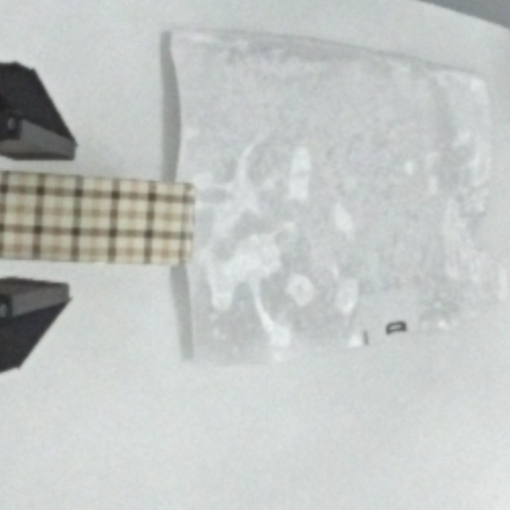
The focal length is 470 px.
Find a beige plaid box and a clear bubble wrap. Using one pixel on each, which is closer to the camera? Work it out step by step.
Beige plaid box: at (78, 204), depth ~ 15.8 cm
Clear bubble wrap: at (346, 257), depth ~ 30.4 cm
Depths: 15.8 < 30.4
Answer: beige plaid box
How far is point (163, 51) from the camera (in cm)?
27.7
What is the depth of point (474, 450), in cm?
38.9
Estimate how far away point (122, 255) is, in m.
0.164
